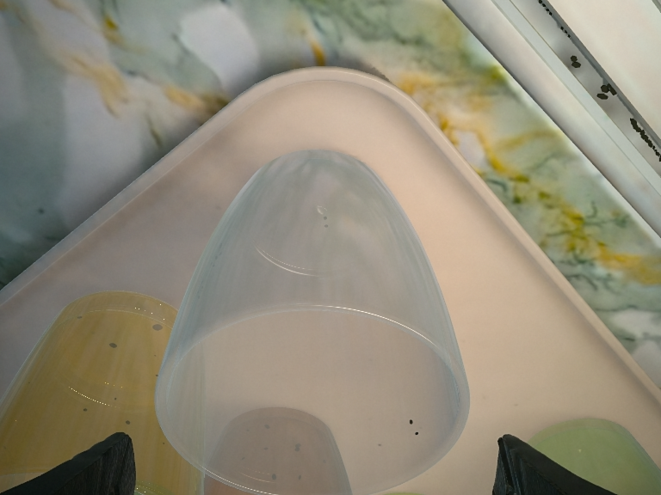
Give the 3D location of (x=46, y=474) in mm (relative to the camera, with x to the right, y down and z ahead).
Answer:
(-54, 43, 135)

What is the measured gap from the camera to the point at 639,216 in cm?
23.5

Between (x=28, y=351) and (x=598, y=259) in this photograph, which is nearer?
(x=598, y=259)

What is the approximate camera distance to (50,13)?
19.1cm

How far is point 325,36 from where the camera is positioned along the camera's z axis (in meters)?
0.195

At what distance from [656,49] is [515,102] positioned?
39 millimetres

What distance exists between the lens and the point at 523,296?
9.96 inches

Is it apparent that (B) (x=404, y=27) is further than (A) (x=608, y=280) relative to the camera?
No

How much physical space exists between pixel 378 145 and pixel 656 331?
5.35 inches

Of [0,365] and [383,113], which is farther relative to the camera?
[0,365]

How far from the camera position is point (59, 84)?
0.204 m

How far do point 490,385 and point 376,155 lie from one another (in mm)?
118

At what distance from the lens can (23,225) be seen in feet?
0.774

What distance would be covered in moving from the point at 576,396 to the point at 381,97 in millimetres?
158

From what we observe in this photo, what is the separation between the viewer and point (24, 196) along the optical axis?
0.750 feet

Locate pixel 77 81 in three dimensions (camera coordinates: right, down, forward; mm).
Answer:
(-72, -47, 203)

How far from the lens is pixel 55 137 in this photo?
0.215 metres

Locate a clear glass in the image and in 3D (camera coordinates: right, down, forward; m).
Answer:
(324, 401), at (-0.002, 0.045, 0.211)
